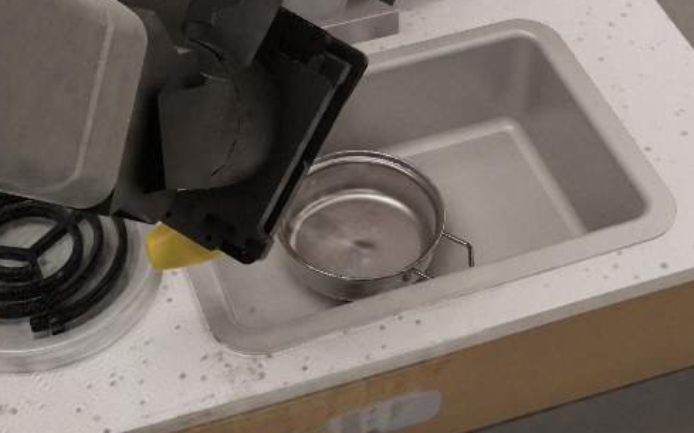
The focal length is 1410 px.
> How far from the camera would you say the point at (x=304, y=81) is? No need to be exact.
0.56 m.
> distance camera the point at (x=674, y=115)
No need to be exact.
0.81 m.
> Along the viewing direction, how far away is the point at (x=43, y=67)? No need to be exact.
0.33 m.
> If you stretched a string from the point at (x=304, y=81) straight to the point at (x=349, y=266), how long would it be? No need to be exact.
0.27 m.
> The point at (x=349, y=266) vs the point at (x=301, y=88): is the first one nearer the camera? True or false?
False.
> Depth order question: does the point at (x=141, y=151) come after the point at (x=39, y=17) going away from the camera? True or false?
True.
